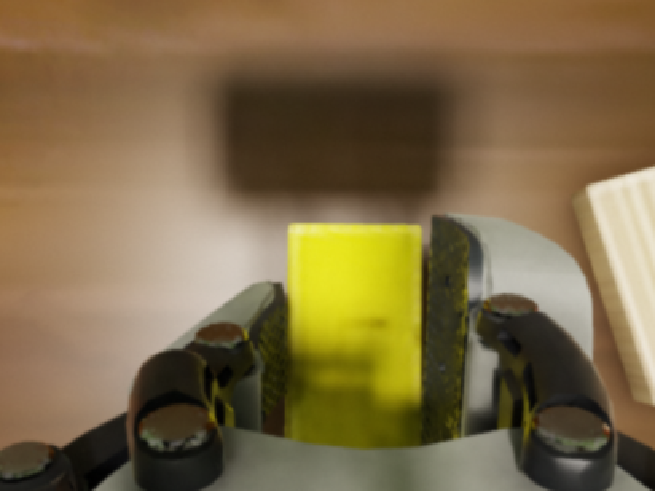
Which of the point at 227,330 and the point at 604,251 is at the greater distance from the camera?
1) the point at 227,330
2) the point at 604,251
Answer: 2) the point at 604,251
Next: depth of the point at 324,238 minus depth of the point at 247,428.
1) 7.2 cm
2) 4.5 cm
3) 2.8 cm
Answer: 2) 4.5 cm
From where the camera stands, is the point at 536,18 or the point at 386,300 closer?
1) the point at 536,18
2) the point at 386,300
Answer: 2) the point at 386,300
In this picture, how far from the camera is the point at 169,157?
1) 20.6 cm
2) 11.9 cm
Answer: 1) 20.6 cm
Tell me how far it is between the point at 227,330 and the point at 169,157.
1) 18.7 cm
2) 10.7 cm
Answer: 2) 10.7 cm
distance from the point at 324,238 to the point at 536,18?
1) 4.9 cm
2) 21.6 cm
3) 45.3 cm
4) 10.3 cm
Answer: 4) 10.3 cm
